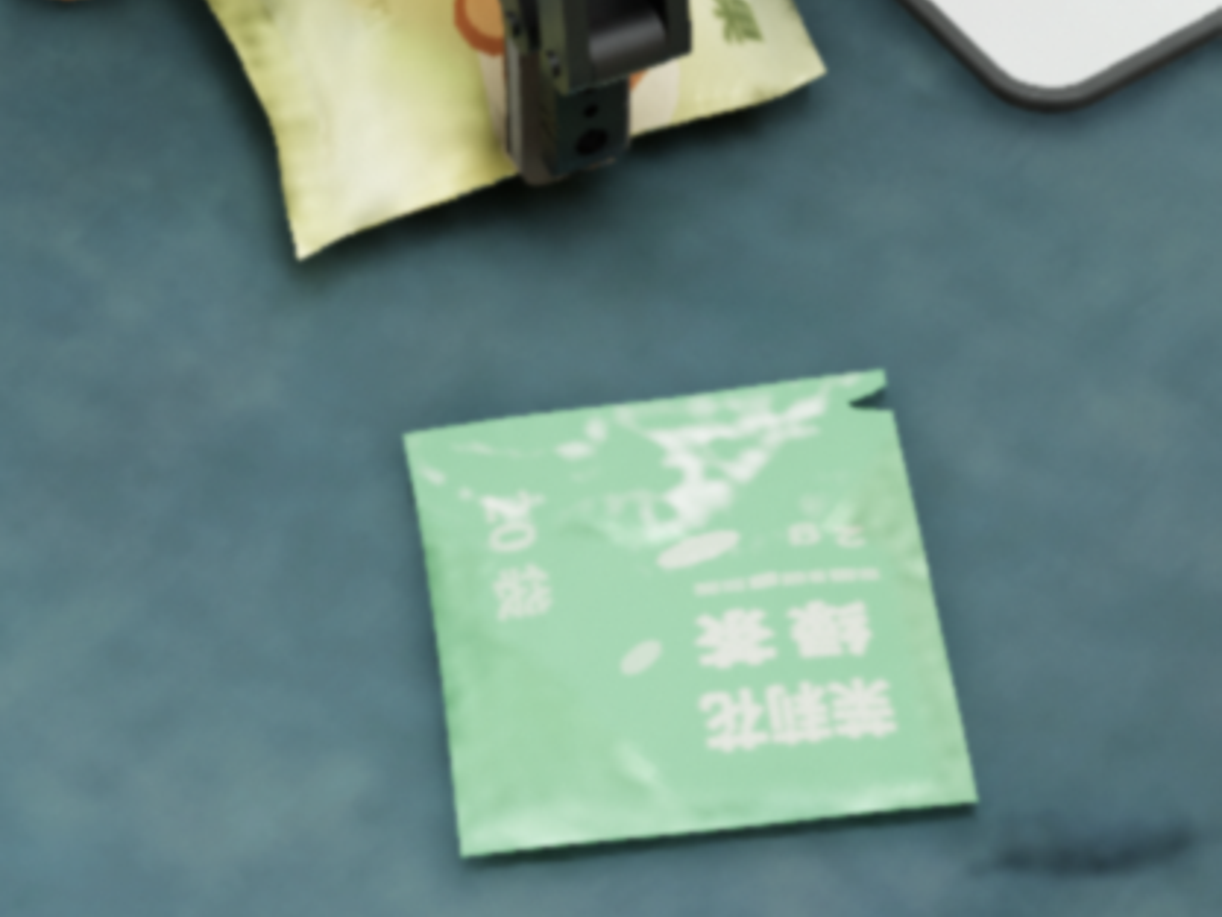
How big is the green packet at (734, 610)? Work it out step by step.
Actual span ≈ 8.7 cm
Edge pixels: (440, 648), (931, 585)
Apparent span = √((931 − 440)² + (648 − 585)²) = 495 px
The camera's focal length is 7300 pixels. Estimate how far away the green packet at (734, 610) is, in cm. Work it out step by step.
Depth = focal length × actual span ÷ apparent span = 7300 × 8.7 ÷ 495 = 128.3 cm
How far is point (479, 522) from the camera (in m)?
1.297
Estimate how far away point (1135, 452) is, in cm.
130.8
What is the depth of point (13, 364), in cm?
133.3
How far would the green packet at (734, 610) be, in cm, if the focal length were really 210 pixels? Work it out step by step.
Depth = focal length × actual span ÷ apparent span = 210 × 8.7 ÷ 495 = 3.7 cm
